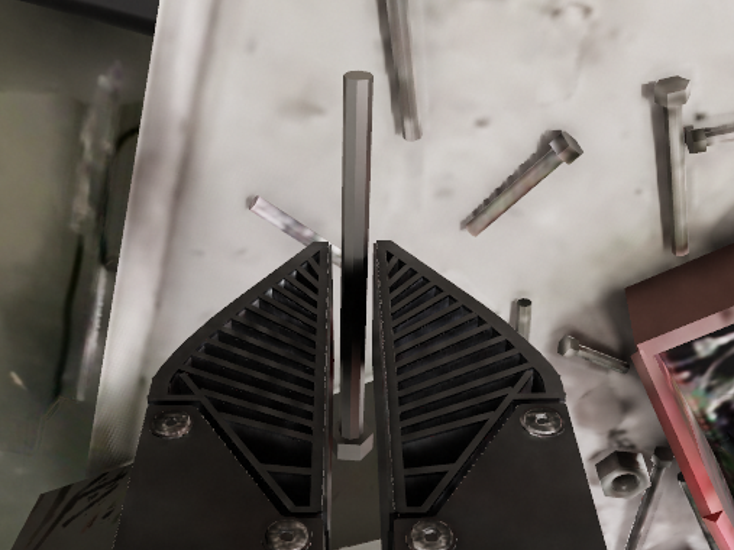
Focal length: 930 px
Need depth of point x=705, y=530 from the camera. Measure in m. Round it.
0.33m

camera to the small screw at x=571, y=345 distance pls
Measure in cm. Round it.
27cm

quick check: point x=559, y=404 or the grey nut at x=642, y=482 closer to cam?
Point x=559, y=404

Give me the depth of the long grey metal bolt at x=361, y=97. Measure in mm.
143mm

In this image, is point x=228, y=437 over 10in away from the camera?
No

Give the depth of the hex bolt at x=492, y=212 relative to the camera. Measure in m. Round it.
0.25m

